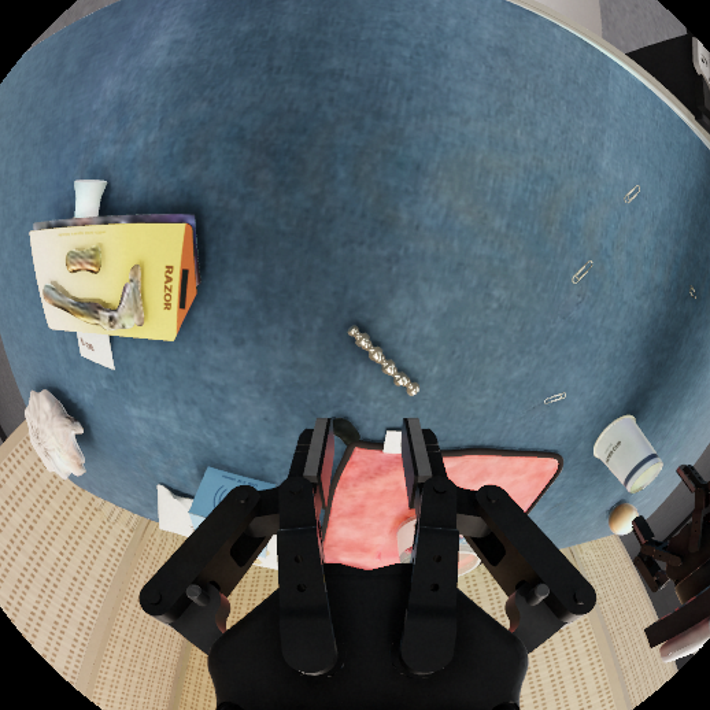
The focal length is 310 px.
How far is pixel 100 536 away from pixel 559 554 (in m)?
1.050

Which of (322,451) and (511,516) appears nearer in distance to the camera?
(511,516)

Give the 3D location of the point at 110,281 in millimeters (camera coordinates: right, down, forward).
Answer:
(-211, -60, 204)

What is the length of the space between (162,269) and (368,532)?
398 mm

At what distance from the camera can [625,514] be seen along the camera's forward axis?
36.8 cm

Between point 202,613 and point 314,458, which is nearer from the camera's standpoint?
point 202,613

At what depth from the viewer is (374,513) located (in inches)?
14.15

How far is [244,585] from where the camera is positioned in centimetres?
88.1

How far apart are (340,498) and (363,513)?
0.144 feet

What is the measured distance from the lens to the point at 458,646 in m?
0.050

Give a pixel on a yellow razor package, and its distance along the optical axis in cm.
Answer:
(98, 265), 18.6 cm

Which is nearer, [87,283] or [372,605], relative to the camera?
[372,605]

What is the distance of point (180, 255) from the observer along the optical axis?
200 millimetres

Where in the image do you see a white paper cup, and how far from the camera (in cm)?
(617, 448), 27.5 cm

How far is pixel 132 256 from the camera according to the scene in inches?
7.62

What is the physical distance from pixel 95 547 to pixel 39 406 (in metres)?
0.618

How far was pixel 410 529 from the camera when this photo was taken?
13.65 inches

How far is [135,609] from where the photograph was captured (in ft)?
1.785

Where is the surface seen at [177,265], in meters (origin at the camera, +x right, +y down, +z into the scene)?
(-0.137, -0.067, 0.205)
